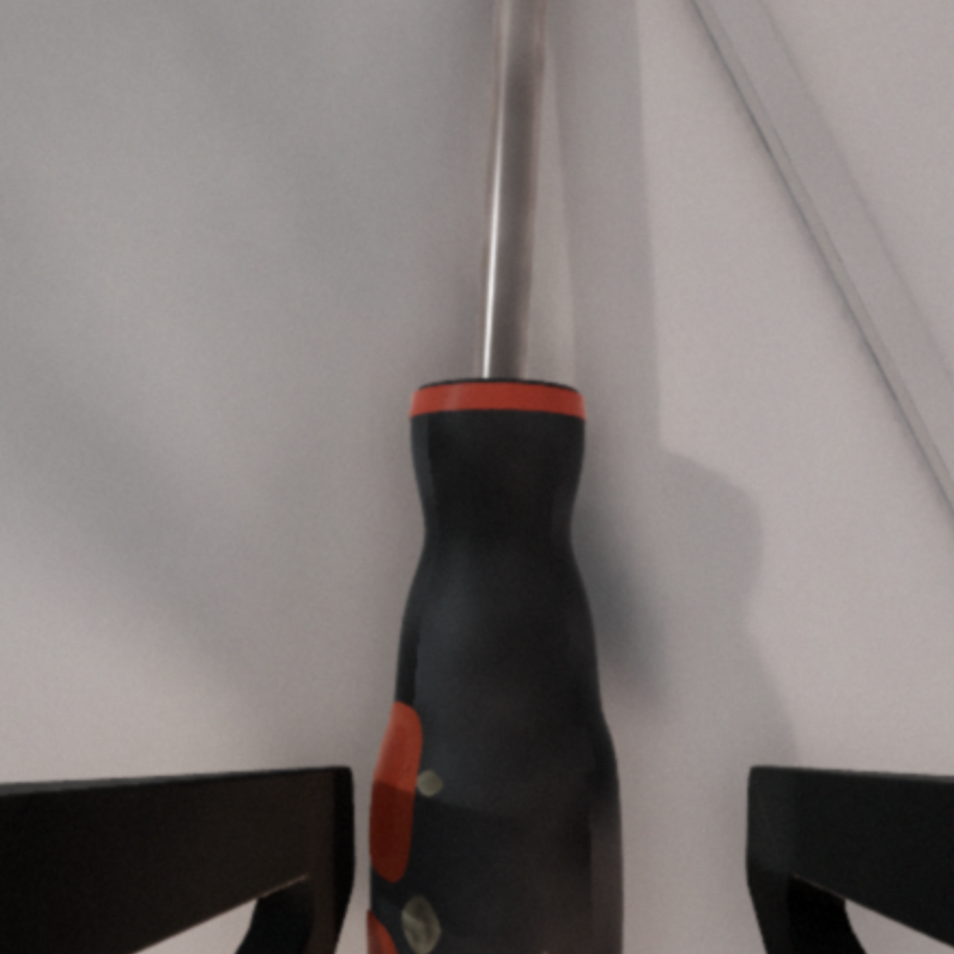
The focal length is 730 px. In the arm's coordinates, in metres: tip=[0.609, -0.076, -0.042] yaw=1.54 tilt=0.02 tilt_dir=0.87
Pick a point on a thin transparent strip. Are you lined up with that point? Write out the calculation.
Thin transparent strip: at (885, 324)
Where the gripper would land: (550, 786)
Gap right in the picture ≈ 0.041 m
Gap up in the picture ≈ 0.059 m
Picture right, in the arm's axes = (cos(yaw), sin(yaw)) = (cos(1.54), sin(1.54)) = (0.031, 1.000)
Picture up, in the arm's axes = (-sin(yaw), cos(yaw)) = (-1.000, 0.031)
Move = gap right * picture right + gap up * picture up = 0.041 * (0.031, 1.000) + 0.059 * (-1.000, 0.031) = (-0.058, 0.043) m
New position = tip + move = (0.609, -0.076) + (-0.058, 0.043) = (0.551, -0.033) m
Length of the move = sqrt((-0.058)^2 + 0.043^2) = 0.072 m
Lined up (within 0.02 m)? 0.072 >= 0.02, so no
